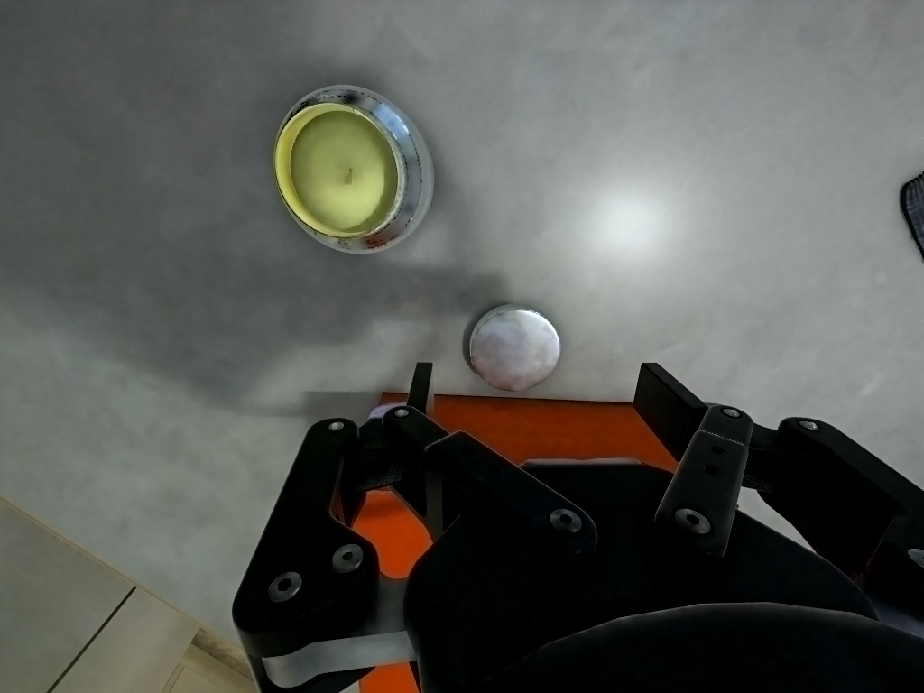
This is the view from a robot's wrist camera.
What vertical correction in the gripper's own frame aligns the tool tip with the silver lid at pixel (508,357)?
Down 1.3 inches
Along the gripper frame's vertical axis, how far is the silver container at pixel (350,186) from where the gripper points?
Up 3.1 inches
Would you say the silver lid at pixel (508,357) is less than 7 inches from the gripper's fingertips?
Yes
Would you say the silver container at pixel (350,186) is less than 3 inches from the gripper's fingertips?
No
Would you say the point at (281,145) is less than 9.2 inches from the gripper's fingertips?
Yes
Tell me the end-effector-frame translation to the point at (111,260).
Left 10.5 inches / up 1.3 inches / forward 3.8 inches
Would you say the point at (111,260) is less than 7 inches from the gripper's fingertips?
No
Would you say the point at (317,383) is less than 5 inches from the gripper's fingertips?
No
